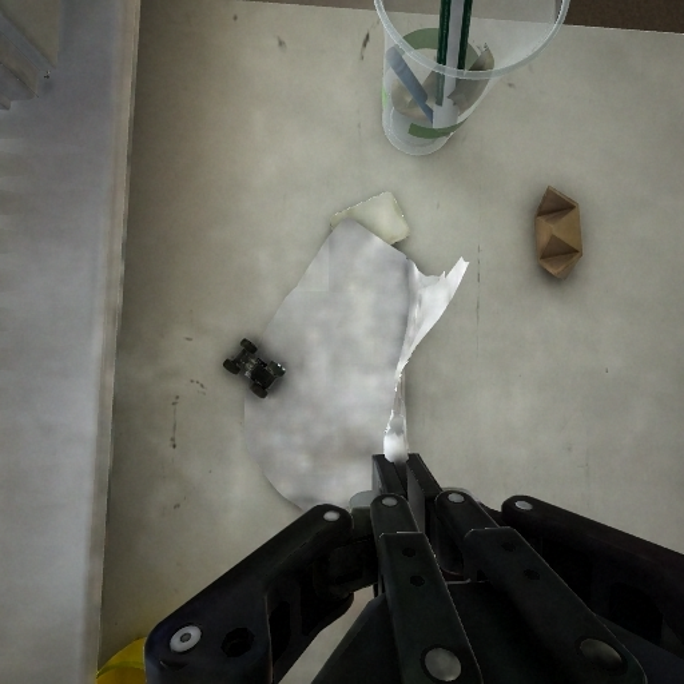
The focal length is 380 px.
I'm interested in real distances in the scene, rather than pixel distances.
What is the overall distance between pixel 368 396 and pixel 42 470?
7.50 inches

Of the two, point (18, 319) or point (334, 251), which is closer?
point (18, 319)

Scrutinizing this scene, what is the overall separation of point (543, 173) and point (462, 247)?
0.09 m

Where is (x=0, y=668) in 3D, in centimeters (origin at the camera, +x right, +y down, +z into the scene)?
(-17.1, 16.4, 19.2)

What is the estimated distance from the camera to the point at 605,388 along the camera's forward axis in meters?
0.28

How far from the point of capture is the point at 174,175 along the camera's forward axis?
27.8 cm

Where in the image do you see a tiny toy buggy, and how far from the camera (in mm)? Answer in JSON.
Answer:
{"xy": [257, 374], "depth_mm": 260}

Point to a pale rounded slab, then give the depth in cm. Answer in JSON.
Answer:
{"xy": [390, 229], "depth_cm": 28.0}

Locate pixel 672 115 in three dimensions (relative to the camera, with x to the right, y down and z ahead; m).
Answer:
(0.255, -0.175, 0.295)

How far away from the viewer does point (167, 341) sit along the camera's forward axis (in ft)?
0.90

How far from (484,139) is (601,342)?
0.18 metres

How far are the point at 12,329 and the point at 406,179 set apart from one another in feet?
0.86

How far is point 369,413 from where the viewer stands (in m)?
0.27

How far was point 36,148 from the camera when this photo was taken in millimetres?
202

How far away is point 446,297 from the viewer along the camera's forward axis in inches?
6.77

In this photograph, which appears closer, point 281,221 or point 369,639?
point 369,639

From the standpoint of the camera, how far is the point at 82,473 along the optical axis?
0.646 ft

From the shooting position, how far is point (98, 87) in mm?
204

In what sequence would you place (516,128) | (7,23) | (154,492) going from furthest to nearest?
(516,128)
(154,492)
(7,23)
